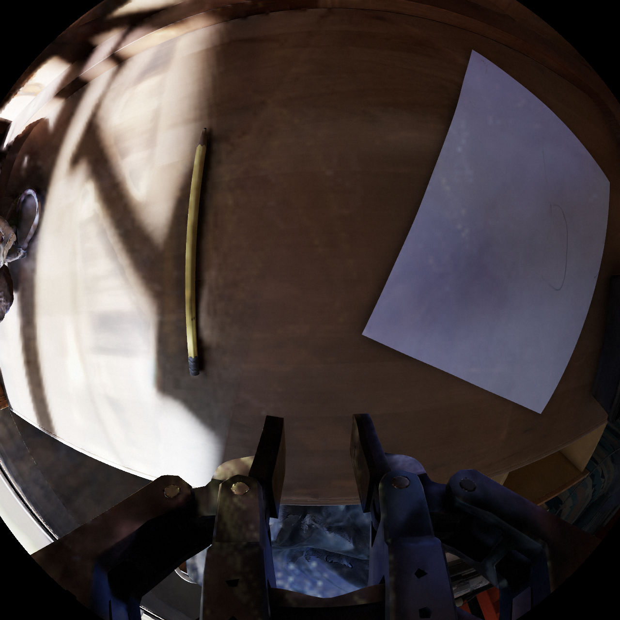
Straight-line range from the fingertips to the yellow pencil: 127 mm.
For the fingers to line up with the surface at [466, 81], the hand should shift 122 mm right.
The lateral correction needed for the surface at [537, 273] is to the right.
Distance from the fingertips to the surface at [537, 364]: 203 mm.
The gripper's vertical error to the surface at [537, 273], expressed in its own frame, is 74 mm up.
